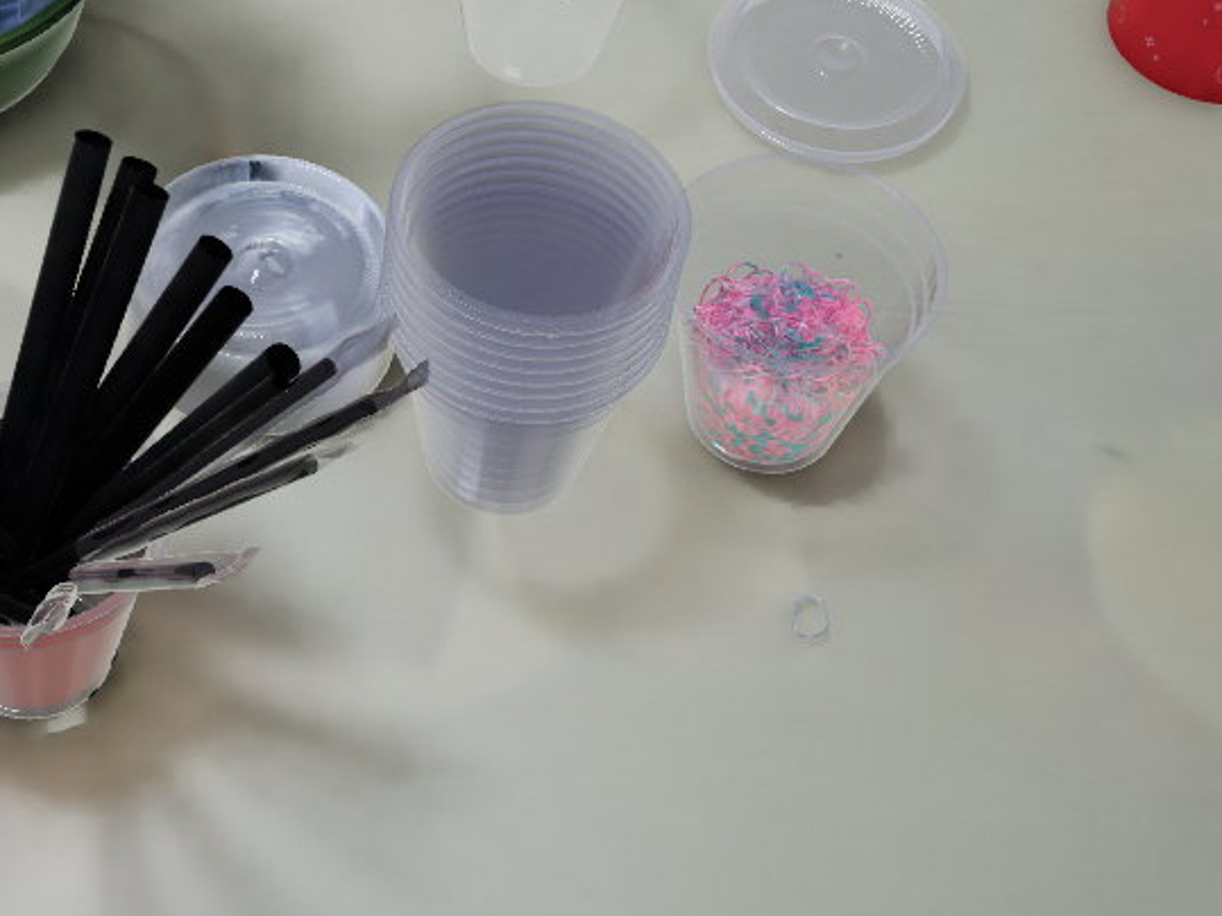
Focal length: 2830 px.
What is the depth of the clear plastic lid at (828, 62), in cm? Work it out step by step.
Real size: about 10.2 cm
Endpoints: (707, 39), (965, 89)
Apparent size = sqrt((965 - 707)^2 + (89 - 39)^2) = 263 px
Depth = focal length * real size / apparent size = 2830 * 10.2 / 263 = 109.8 cm
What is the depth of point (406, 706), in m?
0.943
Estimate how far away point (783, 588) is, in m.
0.975
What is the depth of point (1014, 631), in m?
0.966
